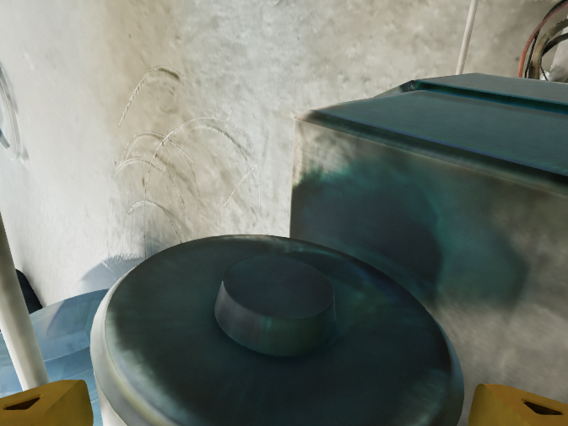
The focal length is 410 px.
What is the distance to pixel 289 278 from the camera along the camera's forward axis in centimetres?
9.9

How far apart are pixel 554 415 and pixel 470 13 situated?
2.863ft

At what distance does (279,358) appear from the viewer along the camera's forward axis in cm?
8.8

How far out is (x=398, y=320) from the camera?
0.103m

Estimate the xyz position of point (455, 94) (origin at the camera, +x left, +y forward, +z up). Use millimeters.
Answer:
(-88, 216, 61)

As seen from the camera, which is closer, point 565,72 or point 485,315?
point 485,315

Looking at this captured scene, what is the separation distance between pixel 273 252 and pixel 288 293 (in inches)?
1.24

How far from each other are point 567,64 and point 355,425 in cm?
80.4

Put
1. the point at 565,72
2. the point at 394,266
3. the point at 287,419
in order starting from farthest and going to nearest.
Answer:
1. the point at 565,72
2. the point at 394,266
3. the point at 287,419

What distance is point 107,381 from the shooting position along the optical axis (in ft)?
0.264

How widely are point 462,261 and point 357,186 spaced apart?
0.046 metres

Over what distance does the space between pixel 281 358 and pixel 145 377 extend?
1.09 inches

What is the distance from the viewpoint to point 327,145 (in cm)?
16.7

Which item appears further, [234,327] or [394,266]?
[394,266]

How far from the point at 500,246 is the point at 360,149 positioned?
2.26 inches

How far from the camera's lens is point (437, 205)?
0.141 m

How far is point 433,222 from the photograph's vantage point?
14.4cm

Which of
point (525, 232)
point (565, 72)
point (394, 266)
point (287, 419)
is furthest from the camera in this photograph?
point (565, 72)

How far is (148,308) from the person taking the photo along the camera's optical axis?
0.097 m

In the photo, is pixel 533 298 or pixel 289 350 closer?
pixel 289 350

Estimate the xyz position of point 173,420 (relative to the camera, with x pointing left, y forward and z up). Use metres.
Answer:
(0.020, 0.073, -0.037)

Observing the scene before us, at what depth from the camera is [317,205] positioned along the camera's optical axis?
182mm

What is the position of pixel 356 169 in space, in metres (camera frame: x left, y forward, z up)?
(-0.028, 0.161, 0.017)
